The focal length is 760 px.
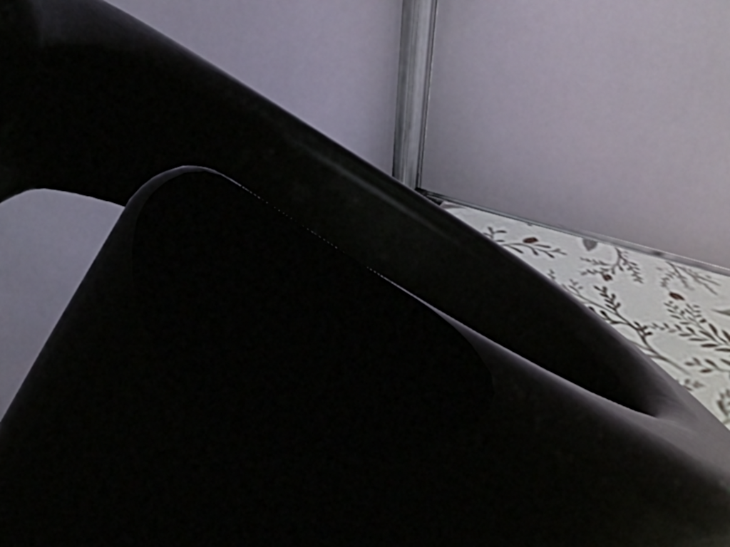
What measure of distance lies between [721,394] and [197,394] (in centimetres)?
44.2

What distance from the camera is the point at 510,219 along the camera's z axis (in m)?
0.564

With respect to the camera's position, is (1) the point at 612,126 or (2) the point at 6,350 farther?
(1) the point at 612,126

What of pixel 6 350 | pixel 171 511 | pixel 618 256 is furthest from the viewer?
pixel 618 256

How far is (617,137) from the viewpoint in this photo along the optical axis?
534 millimetres

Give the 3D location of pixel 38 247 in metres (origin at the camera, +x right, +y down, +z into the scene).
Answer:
(-0.134, -0.011, 0.313)

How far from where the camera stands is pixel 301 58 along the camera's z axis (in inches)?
17.50

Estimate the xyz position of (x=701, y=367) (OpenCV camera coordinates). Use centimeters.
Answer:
(19.0, 5.3, 43.2)

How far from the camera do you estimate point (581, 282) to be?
498mm

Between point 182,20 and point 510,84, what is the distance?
279mm

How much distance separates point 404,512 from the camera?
0.018 meters

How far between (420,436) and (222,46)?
381 millimetres

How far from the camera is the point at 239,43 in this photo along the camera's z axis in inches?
15.32

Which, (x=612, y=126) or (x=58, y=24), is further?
(x=612, y=126)

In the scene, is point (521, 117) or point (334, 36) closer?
point (334, 36)

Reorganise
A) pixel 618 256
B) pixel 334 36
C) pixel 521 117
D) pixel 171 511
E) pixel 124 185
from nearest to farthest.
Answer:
pixel 171 511 → pixel 124 185 → pixel 334 36 → pixel 618 256 → pixel 521 117

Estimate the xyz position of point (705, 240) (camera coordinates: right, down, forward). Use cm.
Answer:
(24.0, -2.3, 53.9)

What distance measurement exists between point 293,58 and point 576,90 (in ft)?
0.691

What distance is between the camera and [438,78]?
1.896ft

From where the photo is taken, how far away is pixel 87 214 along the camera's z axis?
0.332 meters

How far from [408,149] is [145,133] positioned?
56.3 centimetres

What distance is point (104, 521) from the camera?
18mm

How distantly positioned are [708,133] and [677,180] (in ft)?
0.127
